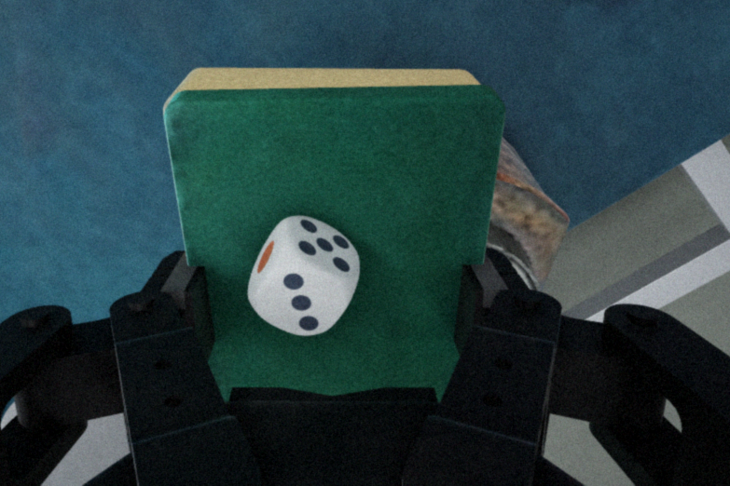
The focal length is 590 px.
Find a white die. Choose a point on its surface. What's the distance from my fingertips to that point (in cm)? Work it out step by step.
Where the fingertips would meet: at (333, 268), depth ≈ 15.5 cm
White die: at (311, 270), depth ≈ 11.0 cm
Ahead = object depth - fingertip depth = 11.0 - 15.5 = -4.5 cm
Right of the fingertips ≈ -0.6 cm
Down from the fingertips ≈ -0.6 cm
Distance = sqrt(ahead^2 + right^2 + down^2) = sqrt((-4.5)^2 + (-0.6)^2 + (-0.6)^2) = 4.6 cm
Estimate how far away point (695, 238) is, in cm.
96.2
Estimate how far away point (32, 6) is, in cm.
22.9
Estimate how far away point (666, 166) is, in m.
0.26
